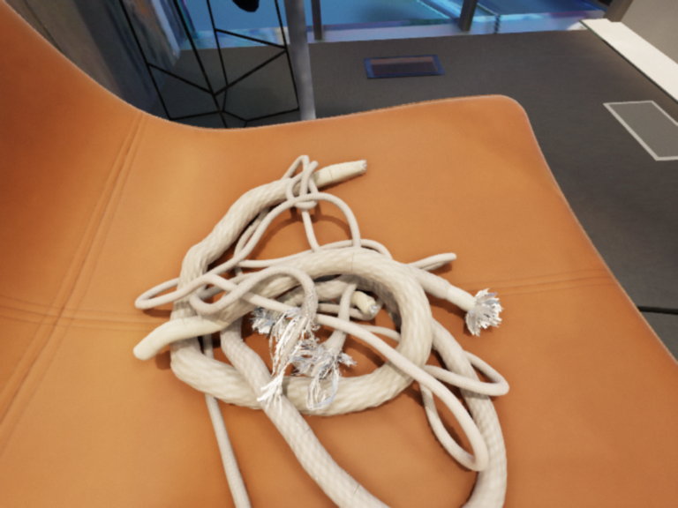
1. Judging from the image, how far is the stool at (259, 67) from the long white cord at (433, 371)? (Unit: meters)
It comes to 1.467 m.
2. Figure out whether the braided white rope at (315, 459) or the long white cord at (433, 371) is nearer the camera.
Closer: the braided white rope
3. Tell me the distance between the braided white rope at (315, 459) and the spot at (93, 281). (Unit: meters)
They're about 0.198 m apart.
4. In this image, which is closer: the stool at (259, 67) or the spot at (224, 360)?
Going with the spot at (224, 360).
5. What distance separates the spot at (372, 220) from the camera? (Unit: meters)
Approximately 0.270 m.
6. What's the depth of the spot at (93, 281) in this frame? (Unit: meters)
0.220 m.
7. What depth does the camera see the spot at (309, 88) at? (Unit: meters)
It's roughly 1.002 m from the lens.
8. I want to know how far the spot at (7, 487) is from the camera. (Unit: meters)
Approximately 0.148 m.
